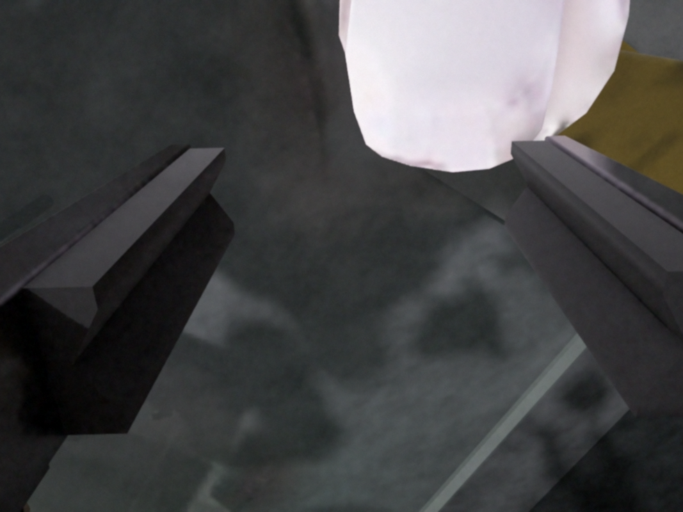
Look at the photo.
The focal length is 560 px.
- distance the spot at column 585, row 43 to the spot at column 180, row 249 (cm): 11.0
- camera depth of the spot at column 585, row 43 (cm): 13.8
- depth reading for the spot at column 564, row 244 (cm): 9.9
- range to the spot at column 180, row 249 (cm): 10.2
